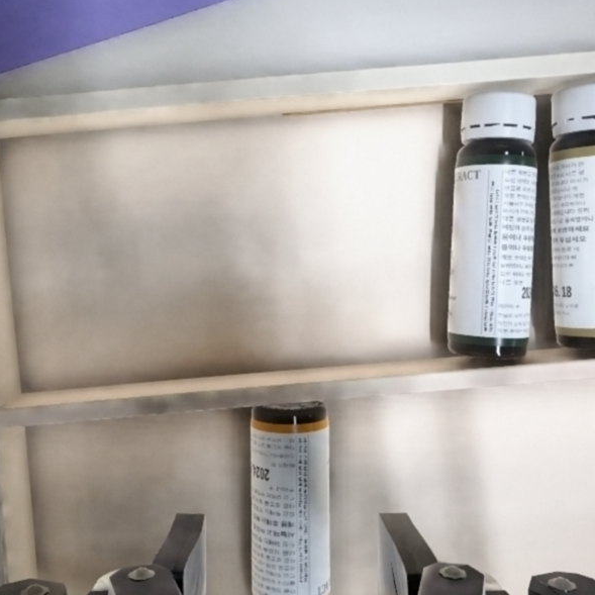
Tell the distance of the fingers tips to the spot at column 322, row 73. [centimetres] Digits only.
13.0
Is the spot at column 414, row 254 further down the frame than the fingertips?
no
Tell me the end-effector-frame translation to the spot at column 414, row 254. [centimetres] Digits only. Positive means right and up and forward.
[4.1, 7.6, 4.8]
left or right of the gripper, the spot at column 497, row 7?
right
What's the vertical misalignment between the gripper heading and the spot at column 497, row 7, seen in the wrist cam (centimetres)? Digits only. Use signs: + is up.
15.6
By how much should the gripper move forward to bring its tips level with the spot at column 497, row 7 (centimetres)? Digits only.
5.0
